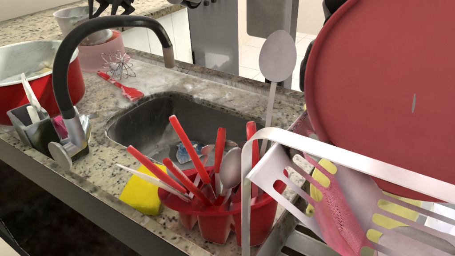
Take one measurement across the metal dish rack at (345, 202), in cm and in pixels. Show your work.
Physical span ≈ 19.1 cm
Opposite edges: (241, 182), (446, 182)
Span in the image = 446 - 241 = 205 px
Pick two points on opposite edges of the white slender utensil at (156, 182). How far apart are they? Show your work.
Physical span ≈ 11.0 cm
Opposite edges: (127, 167), (192, 200)
Span in the image = √((192 - 127)² + (200 - 167)²) = 73 px
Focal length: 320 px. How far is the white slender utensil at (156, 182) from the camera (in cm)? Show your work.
Depth = focal length × physical span / span in the image = 320 × 11.0 / 73 = 48.2 cm
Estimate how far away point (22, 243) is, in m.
1.408
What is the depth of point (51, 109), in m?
0.865
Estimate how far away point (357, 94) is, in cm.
37.2
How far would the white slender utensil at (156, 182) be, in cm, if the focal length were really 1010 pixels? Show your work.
Depth = focal length × physical span / span in the image = 1010 × 11.0 / 73 = 152.2 cm
